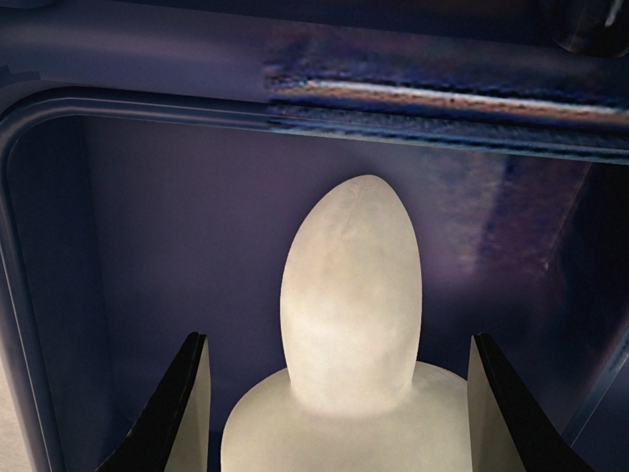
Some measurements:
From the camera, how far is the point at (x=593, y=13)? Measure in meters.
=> 0.093 m
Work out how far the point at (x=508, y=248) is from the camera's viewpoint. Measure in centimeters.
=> 16.0 cm
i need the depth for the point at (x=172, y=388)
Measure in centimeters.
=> 11.6 cm
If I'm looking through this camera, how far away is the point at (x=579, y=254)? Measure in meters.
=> 0.146 m
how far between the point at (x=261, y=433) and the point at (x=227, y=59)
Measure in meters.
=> 0.084 m
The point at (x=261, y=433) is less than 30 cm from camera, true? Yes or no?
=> yes
